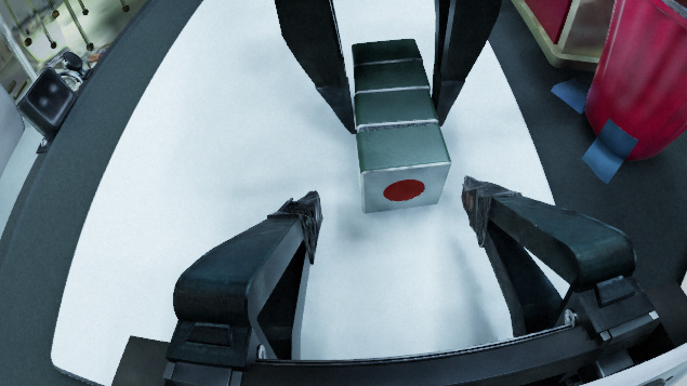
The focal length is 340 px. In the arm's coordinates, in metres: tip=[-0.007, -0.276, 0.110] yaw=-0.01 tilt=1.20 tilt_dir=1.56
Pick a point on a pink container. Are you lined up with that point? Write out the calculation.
Pink container: pixel (641, 71)
Where the gripper would land if it went straight down: (392, 213)
Gap right in the picture: about 0.133 m
Gap up in the picture: about 0.031 m
Picture right, in the arm's axes = (cos(yaw), sin(yaw)) = (cos(-0.01), sin(-0.01)) = (1.000, -0.010)
Picture up, in the arm's axes = (-sin(yaw), cos(yaw)) = (0.010, 1.000)
Move = gap right * picture right + gap up * picture up = 0.133 * (1.000, -0.010) + 0.031 * (0.010, 1.000) = (0.133, 0.030) m
New position = tip + move = (-0.007, -0.276) + (0.133, 0.030) = (0.126, -0.246) m
Distance to move = sqrt(0.133^2 + 0.030^2) = 0.136 m
Lined up (within 0.02 m)? 0.136 >= 0.02, so no
